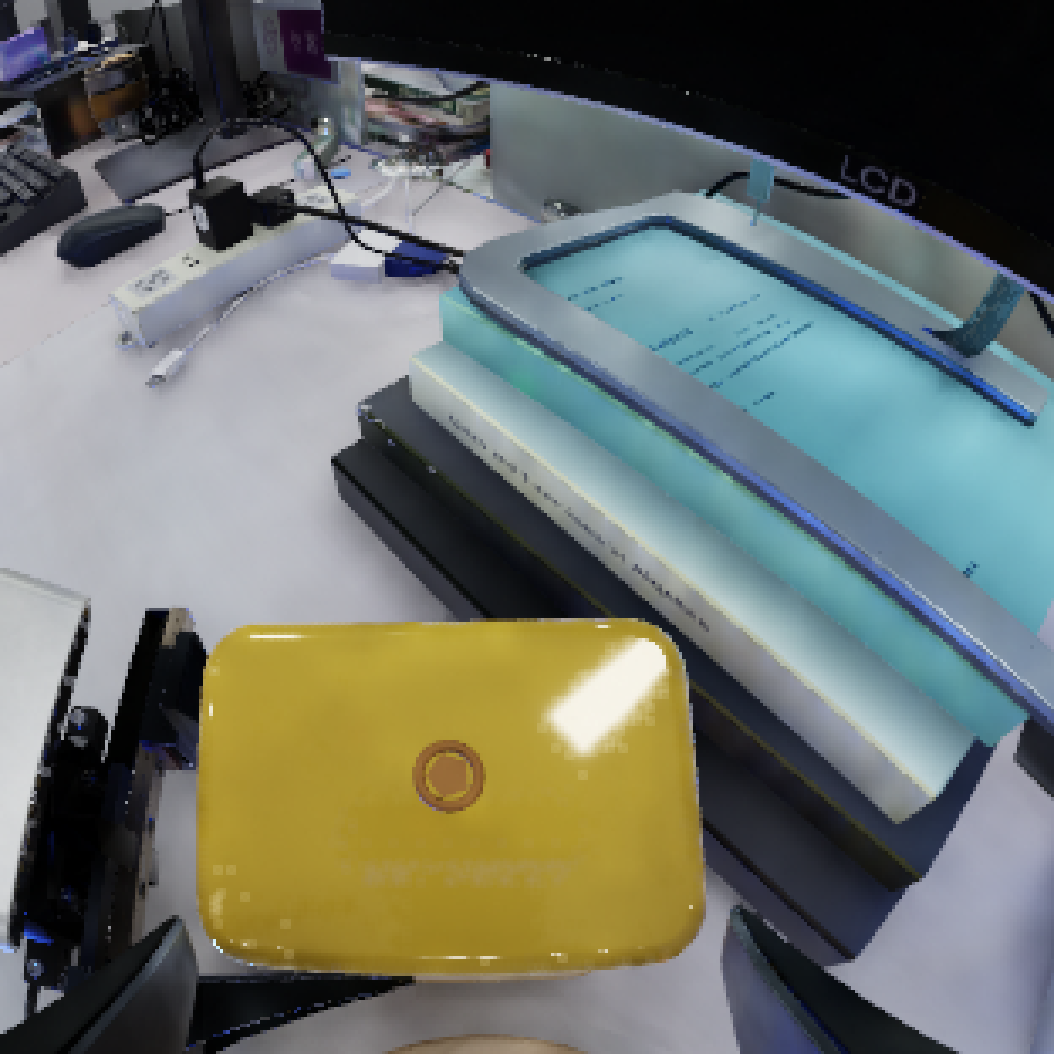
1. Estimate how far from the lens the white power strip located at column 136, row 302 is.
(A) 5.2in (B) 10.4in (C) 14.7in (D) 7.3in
C
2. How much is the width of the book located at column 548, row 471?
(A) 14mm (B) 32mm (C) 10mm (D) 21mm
B
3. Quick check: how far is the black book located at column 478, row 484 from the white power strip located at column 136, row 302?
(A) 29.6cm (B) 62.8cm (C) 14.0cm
A
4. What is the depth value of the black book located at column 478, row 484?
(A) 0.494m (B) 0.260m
B
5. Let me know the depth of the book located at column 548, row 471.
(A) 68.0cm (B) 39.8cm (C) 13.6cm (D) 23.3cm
D
